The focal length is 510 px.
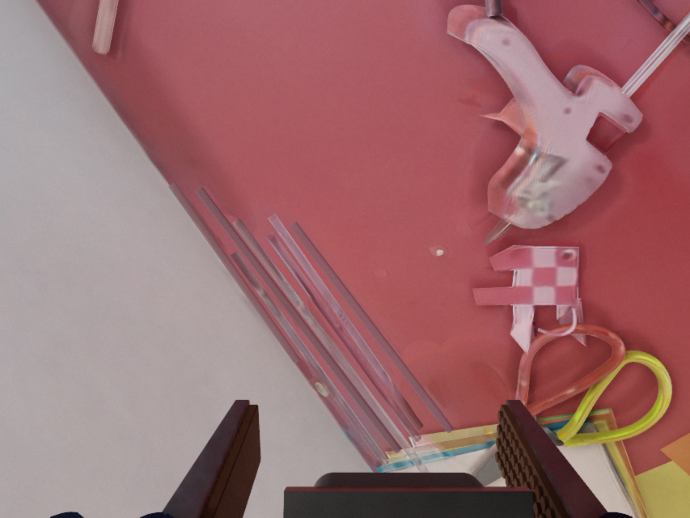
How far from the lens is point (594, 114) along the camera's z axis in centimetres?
31.4

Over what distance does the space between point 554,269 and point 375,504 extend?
35.6 centimetres

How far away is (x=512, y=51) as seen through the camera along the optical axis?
30.9 centimetres

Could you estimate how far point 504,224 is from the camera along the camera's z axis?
1.169ft

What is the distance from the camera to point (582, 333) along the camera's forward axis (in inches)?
14.91

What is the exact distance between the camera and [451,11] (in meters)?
0.324

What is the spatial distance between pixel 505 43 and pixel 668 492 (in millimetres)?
384

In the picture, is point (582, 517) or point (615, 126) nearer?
point (582, 517)

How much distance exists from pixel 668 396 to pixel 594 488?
4.56 inches

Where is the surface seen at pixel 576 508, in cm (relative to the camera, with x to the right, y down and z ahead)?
(5.1, 5.5, 11.3)

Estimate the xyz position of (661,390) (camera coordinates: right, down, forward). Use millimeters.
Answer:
(235, 98, 375)

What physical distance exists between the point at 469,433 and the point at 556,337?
130mm

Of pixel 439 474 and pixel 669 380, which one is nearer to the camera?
pixel 439 474

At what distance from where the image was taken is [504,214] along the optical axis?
35.2 cm

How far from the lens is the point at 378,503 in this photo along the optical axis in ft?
0.183

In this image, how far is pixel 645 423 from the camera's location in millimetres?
388

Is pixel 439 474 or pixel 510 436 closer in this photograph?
pixel 439 474

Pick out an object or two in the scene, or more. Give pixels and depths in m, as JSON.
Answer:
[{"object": "pink glue gun", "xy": [576, 128], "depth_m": 0.315}]
